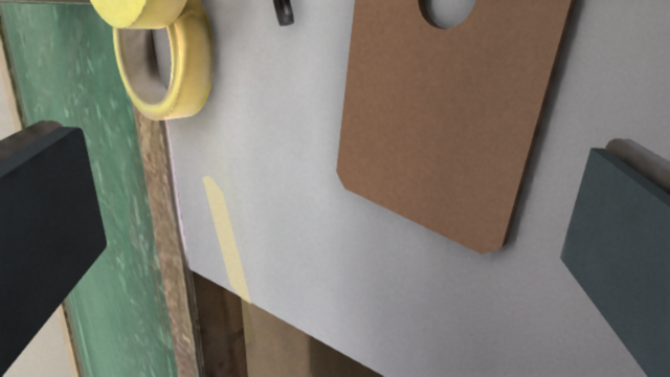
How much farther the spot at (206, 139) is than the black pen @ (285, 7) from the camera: 10 centimetres.
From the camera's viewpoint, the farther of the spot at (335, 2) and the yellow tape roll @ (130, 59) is the yellow tape roll @ (130, 59).
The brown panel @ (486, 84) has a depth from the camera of 18 centimetres.
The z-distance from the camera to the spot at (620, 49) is 15 centimetres.
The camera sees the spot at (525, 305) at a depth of 19 centimetres.
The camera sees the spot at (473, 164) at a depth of 19 centimetres.
